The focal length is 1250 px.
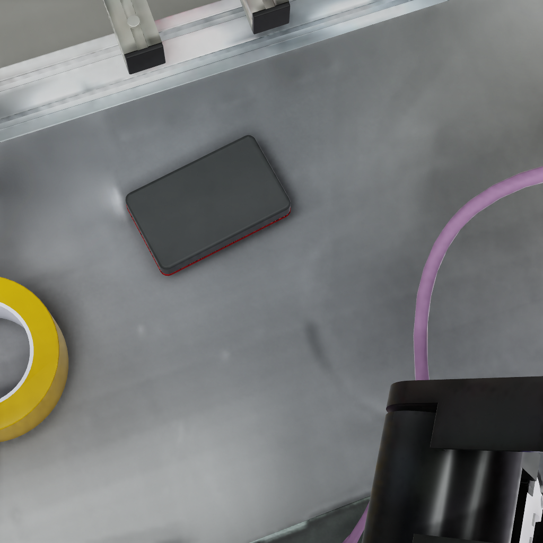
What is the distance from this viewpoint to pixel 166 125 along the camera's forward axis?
3.149 ft

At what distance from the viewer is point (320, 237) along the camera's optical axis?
0.939 metres

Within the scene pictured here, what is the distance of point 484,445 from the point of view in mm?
485

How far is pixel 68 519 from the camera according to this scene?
0.881 m

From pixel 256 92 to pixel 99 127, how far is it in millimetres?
123

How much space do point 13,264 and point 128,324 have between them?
0.318ft

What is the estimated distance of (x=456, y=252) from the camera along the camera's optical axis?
938mm

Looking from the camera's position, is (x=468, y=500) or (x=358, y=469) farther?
(x=358, y=469)

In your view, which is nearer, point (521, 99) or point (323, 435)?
point (323, 435)

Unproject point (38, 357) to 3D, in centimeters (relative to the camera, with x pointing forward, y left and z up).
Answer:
(86.2, 16.0, -5.9)

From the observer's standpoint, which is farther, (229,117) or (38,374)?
(229,117)

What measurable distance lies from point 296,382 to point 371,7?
31.3cm

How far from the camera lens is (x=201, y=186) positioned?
3.034 ft

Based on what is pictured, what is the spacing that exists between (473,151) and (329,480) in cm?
27.4

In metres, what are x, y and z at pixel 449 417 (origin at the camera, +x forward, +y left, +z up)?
(0.505, -0.072, -0.059)

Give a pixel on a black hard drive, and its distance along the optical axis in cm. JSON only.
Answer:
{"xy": [211, 195], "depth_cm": 92.3}

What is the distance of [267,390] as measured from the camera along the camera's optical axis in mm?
908

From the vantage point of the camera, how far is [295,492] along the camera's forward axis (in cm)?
88.9
